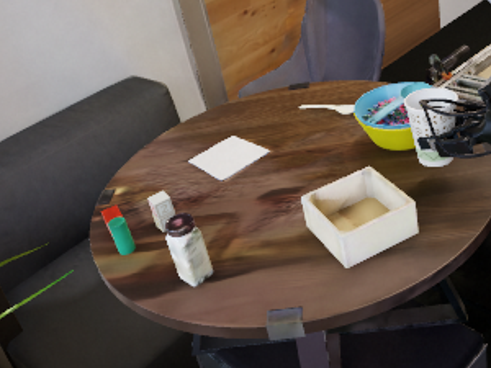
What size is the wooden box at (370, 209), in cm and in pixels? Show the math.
Physical size ≈ 15.6 cm
Endpoints: (316, 237), (403, 193)
Apparent size = √((403 − 316)² + (237 − 193)²) = 97 px
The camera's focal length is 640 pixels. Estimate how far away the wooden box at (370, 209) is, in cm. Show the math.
Depth = focal length × physical size / apparent size = 640 × 15.6 / 97 = 102.9 cm
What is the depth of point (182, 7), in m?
2.753
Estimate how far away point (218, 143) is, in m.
1.351
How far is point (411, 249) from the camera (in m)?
0.960
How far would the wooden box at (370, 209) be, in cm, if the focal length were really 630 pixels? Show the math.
Depth = focal length × physical size / apparent size = 630 × 15.6 / 97 = 101.3 cm
